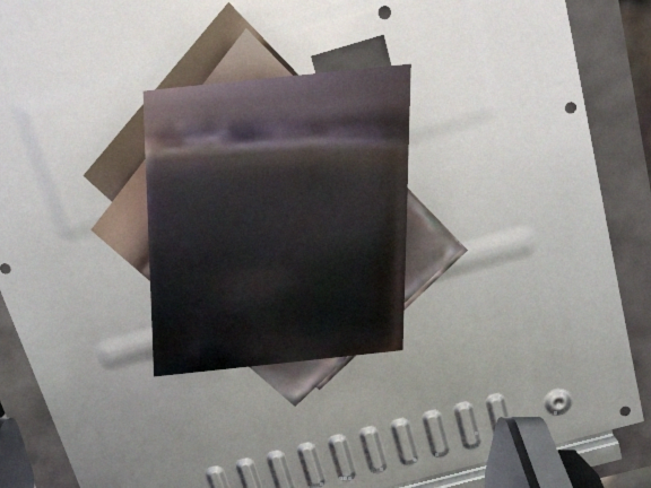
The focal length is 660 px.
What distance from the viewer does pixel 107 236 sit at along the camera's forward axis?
197 millimetres

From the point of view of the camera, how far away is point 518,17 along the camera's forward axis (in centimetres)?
24.8

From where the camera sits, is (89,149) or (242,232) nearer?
(242,232)

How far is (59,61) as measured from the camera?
0.799 feet

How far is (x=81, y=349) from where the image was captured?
0.882 feet

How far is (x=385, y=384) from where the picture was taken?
0.28 metres

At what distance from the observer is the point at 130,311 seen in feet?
0.87

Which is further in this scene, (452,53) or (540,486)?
(452,53)

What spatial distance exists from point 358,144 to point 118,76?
0.12 meters

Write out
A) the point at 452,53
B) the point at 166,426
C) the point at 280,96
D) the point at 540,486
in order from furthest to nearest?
the point at 166,426, the point at 452,53, the point at 280,96, the point at 540,486

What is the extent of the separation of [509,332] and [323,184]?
132 mm

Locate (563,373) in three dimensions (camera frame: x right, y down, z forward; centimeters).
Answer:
(9.9, 5.4, 28.0)

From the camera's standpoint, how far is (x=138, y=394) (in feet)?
0.90

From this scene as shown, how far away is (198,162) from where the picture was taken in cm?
17.8

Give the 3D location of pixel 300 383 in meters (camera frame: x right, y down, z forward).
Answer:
(-0.008, 0.044, 0.210)

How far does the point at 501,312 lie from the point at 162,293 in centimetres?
14.7

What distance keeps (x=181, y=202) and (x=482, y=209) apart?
0.13 meters
